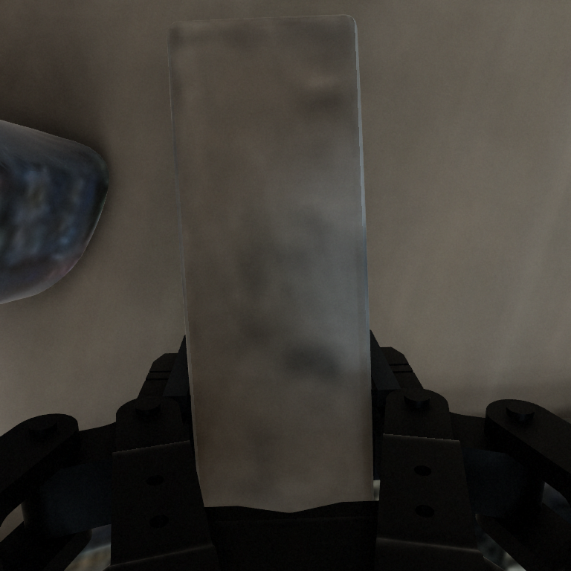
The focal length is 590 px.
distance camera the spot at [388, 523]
It's about 2.9 inches away.

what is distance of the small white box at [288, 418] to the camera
Roughly 4.7 inches from the viewpoint.

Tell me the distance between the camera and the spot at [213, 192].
It's 4.5 inches away.

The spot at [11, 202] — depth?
6.4 inches.

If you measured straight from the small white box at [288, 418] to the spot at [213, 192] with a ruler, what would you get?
About 1.9 inches apart.

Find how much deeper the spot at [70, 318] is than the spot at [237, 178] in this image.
It's 4.8 inches farther away.

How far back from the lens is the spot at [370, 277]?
Around 9.4 inches.

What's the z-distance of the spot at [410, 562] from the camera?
About 2.6 inches from the camera.

